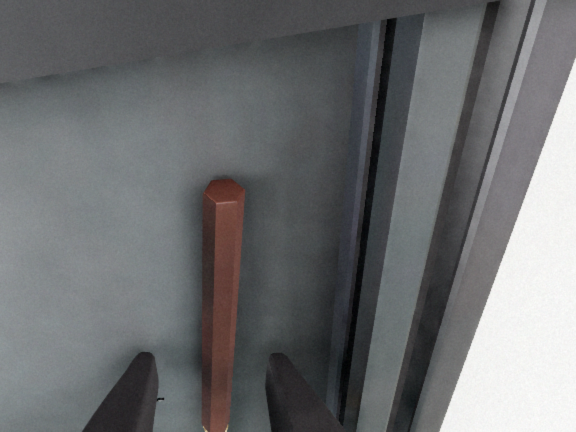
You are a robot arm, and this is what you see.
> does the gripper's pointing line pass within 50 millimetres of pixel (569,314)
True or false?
false
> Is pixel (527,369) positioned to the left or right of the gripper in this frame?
right
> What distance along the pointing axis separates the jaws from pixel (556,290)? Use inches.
~1.7 inches
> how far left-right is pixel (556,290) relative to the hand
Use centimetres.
9.6 centimetres to the right
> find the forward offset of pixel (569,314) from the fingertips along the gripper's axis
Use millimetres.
~46 millimetres
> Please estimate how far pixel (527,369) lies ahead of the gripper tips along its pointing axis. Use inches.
~2.0 inches
